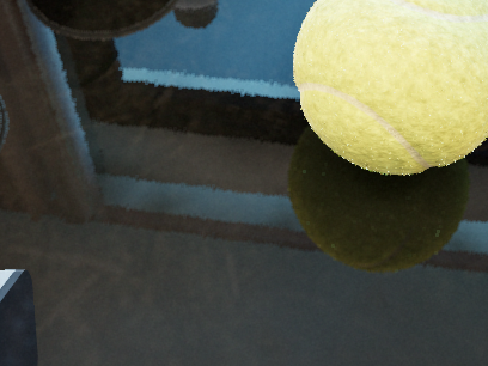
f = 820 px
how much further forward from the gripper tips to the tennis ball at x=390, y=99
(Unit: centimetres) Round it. 7
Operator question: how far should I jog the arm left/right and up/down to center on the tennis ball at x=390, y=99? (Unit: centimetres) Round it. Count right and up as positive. 3, 3
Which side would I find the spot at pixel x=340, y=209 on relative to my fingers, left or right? right
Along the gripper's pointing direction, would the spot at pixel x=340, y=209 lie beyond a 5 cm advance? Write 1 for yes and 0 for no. 1
